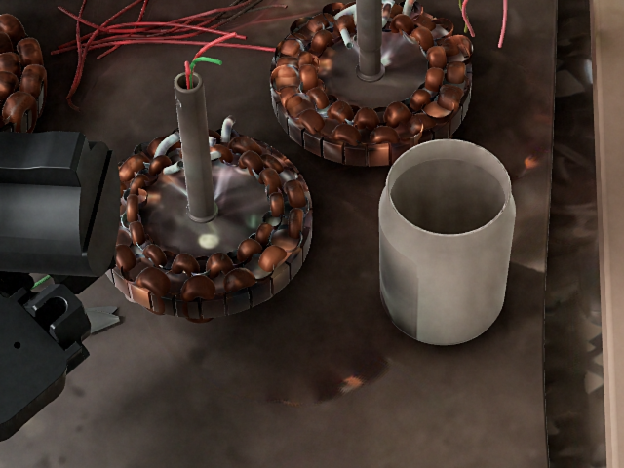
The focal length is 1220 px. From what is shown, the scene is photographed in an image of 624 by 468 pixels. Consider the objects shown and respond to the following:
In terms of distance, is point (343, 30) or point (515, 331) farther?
point (343, 30)

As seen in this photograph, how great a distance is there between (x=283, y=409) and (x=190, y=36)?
1.045 ft

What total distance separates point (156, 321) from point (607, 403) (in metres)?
0.282

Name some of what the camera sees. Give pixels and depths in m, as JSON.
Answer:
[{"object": "stator", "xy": [347, 88], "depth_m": 0.817}, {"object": "off-white jar", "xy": [425, 268], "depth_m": 0.671}]

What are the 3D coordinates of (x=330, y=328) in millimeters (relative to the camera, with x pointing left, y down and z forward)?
(-11, 58, 750)

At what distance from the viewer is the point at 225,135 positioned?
30.76 inches

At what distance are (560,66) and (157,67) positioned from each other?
0.296 meters

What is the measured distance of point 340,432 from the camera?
27.88 inches

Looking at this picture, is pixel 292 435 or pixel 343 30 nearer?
pixel 292 435

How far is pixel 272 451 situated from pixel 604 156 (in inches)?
10.33

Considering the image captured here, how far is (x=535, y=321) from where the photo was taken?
74.5cm

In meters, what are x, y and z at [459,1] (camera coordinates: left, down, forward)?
(-0.090, -0.141, 0.740)

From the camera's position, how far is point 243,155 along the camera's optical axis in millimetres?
773

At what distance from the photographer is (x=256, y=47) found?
89.1cm

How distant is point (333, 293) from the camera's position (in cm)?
76.5

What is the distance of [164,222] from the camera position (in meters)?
0.751

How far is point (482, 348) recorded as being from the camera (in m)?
0.736

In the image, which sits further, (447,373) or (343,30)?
(343,30)
